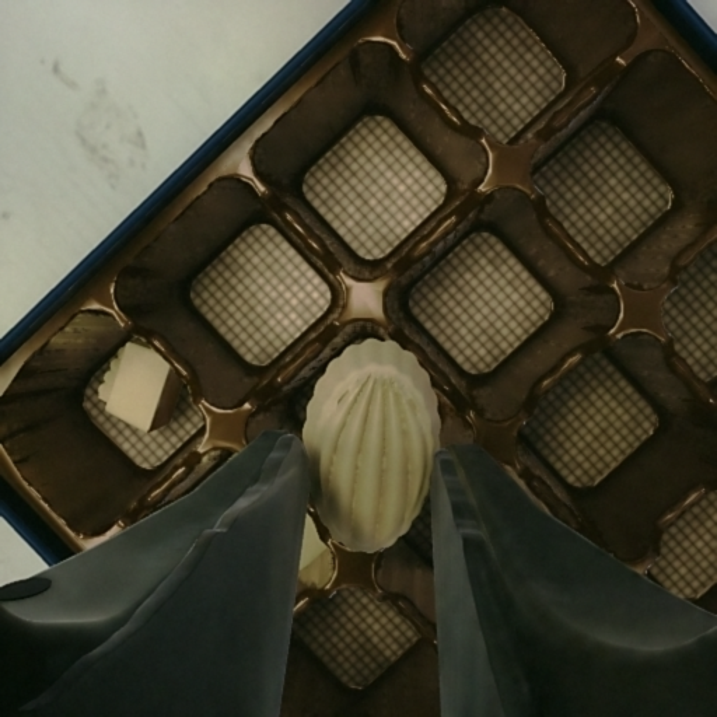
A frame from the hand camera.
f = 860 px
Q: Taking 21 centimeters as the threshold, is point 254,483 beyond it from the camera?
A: no
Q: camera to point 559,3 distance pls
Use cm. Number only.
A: 21.3
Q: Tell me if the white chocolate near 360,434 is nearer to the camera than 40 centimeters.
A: yes
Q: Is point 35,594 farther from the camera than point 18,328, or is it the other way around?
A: point 18,328
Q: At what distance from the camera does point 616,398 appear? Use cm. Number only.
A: 24.2
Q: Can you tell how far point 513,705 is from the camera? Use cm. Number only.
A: 7.4
